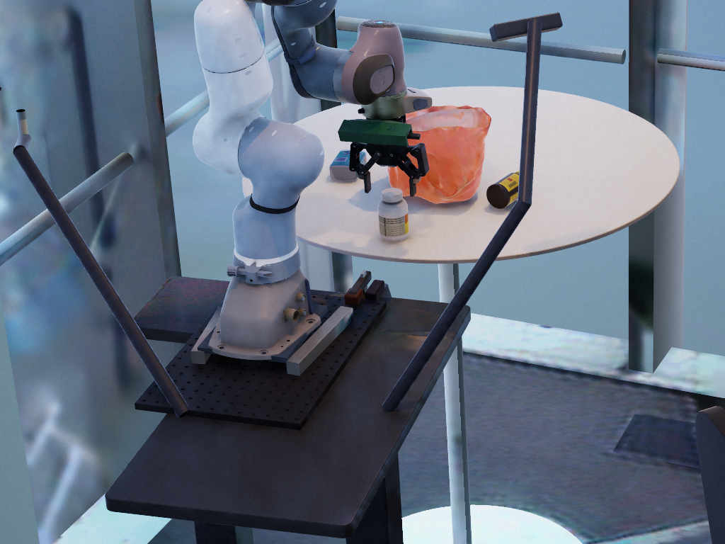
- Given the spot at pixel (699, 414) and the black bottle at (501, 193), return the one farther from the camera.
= black bottle at (501, 193)
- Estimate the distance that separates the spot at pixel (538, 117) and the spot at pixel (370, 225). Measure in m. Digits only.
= 0.64
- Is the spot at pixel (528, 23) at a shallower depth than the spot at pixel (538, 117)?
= yes
